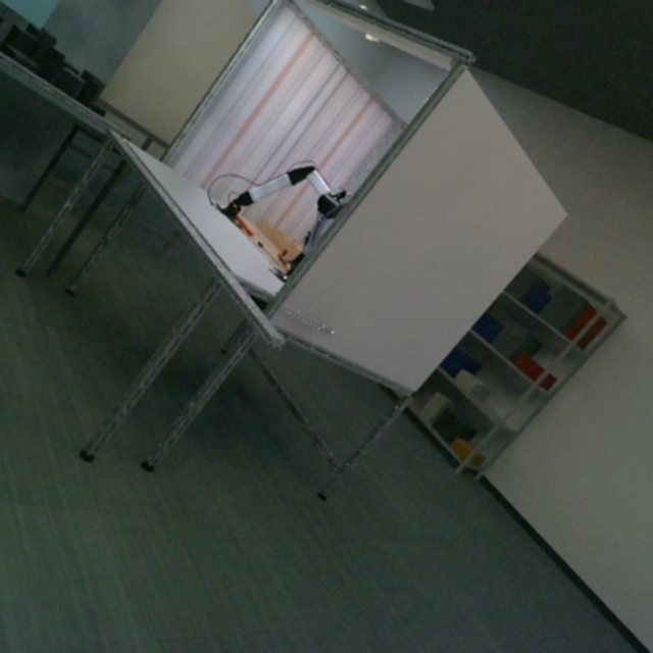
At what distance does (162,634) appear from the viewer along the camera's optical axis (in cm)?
162.5

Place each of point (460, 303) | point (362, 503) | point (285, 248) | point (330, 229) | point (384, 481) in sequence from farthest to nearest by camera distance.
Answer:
point (384, 481) → point (362, 503) → point (285, 248) → point (460, 303) → point (330, 229)

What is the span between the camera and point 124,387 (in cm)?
259.2

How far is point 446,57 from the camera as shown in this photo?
193.4 cm

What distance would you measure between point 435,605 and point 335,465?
787 mm

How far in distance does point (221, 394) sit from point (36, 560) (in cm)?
169.5

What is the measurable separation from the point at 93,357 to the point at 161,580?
1157 mm

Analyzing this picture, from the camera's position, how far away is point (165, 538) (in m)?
1.957

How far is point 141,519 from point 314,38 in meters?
2.298

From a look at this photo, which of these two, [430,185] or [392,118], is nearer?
[430,185]

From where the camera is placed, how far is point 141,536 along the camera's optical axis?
6.193 ft

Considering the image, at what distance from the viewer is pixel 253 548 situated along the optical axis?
7.339ft

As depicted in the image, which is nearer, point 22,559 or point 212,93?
point 22,559

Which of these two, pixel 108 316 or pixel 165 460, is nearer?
pixel 165 460

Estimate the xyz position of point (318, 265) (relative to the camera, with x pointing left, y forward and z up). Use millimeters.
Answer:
(26, 2055, 205)

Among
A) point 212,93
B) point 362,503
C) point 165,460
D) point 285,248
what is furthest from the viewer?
point 362,503

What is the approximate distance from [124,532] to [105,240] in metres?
1.556

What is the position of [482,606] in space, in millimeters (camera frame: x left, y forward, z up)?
(-815, 3186, -1467)

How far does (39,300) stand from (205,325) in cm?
134.1

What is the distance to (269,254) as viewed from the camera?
270.6cm

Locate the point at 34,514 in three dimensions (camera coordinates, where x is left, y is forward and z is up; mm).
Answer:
(803, 1671, -517)

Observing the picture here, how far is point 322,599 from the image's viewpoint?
7.423 feet

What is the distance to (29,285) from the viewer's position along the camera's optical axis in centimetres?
278.2
